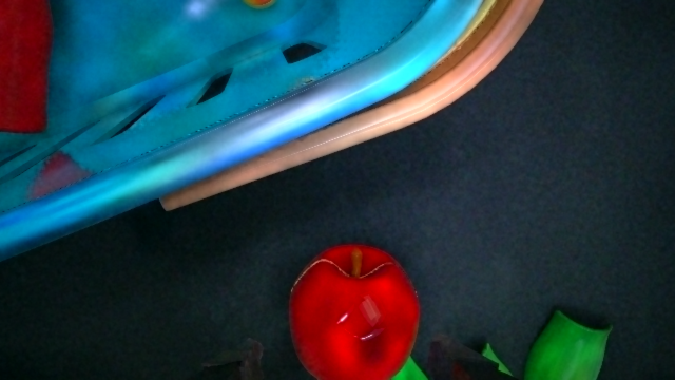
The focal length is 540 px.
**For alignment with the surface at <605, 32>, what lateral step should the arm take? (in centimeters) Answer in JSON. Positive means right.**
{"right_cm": 11}

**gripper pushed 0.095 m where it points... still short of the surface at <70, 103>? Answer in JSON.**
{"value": false}

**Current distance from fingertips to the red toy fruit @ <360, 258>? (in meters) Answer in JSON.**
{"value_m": 0.04}

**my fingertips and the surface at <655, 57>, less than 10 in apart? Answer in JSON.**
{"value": true}

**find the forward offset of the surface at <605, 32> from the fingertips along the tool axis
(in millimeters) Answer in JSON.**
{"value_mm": 42}

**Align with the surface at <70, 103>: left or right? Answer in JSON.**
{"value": "left"}

